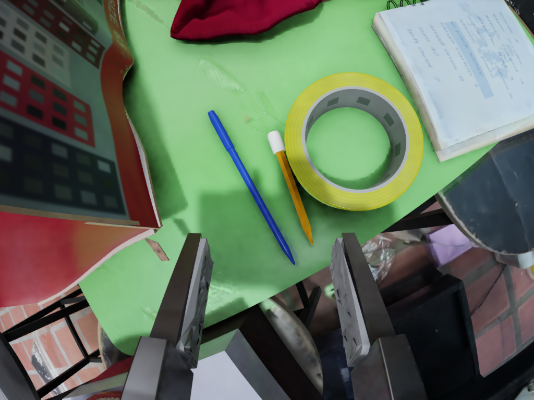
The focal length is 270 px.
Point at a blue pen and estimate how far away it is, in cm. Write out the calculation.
Pixel: (250, 185)
Edge pixels: (209, 111), (293, 264)
Size in pixels = √((293 − 209)² + (264 − 111)²) = 175 px
True size ≈ 16.1 cm
Depth = focal length × true size / size in pixels = 270 × 16.1 / 175 = 24.8 cm
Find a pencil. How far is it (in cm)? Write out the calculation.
Pixel: (276, 139)
Edge pixels: (272, 131), (312, 240)
Size in pixels = √((312 − 272)² + (240 − 131)²) = 116 px
True size ≈ 10.1 cm
Depth = focal length × true size / size in pixels = 270 × 10.1 / 116 = 23.5 cm
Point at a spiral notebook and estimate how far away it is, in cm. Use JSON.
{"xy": [475, 94], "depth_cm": 19.4}
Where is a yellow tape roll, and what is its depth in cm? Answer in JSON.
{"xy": [396, 126], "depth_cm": 20.0}
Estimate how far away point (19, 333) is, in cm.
47.4
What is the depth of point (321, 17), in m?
0.24
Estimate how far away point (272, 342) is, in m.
0.25
